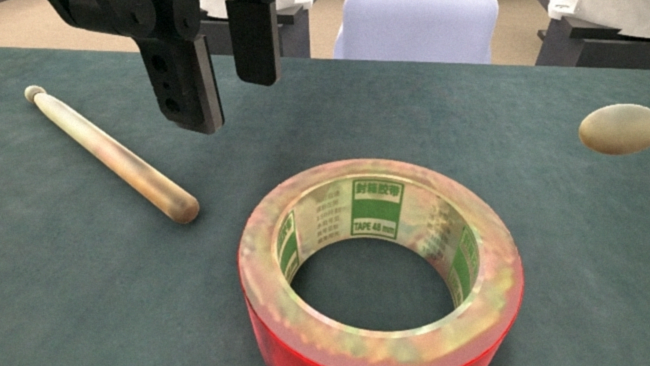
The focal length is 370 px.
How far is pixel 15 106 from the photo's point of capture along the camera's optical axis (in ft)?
1.05

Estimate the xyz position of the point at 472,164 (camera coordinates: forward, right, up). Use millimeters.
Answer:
(244, 97, 12)

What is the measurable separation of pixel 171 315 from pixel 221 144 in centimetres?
13.6

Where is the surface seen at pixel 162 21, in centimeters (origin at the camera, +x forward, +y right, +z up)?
(11.3, -5.0, 5.0)

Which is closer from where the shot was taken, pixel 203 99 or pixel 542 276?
pixel 203 99

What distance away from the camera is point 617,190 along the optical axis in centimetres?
22.1

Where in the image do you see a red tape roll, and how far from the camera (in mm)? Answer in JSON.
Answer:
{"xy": [291, 324], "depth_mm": 114}

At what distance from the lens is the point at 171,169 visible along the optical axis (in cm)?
24.6

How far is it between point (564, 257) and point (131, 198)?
242mm

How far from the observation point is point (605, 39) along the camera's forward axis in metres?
0.42

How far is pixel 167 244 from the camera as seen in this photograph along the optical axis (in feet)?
0.64

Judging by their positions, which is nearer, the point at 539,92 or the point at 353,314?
the point at 353,314

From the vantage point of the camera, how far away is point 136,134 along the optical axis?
28.0cm

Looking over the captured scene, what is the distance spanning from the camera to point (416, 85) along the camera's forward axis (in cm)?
33.6

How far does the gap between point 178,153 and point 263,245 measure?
0.498 ft

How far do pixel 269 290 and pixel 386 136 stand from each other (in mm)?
176

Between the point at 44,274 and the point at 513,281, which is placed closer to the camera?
the point at 513,281

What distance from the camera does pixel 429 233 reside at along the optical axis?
174mm
